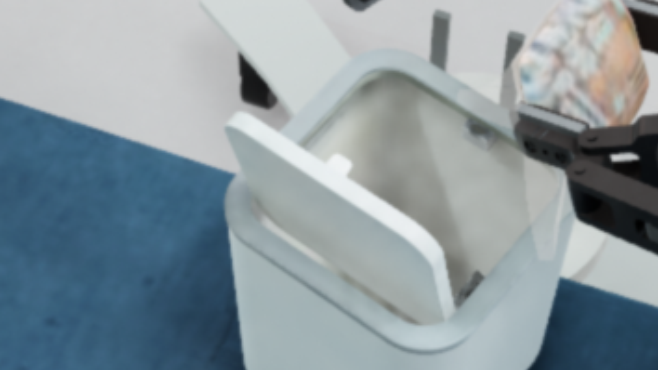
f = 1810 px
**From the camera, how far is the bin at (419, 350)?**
82 centimetres.

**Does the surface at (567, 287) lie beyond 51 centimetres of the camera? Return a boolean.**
True

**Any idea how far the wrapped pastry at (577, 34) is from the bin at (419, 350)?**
16 centimetres.

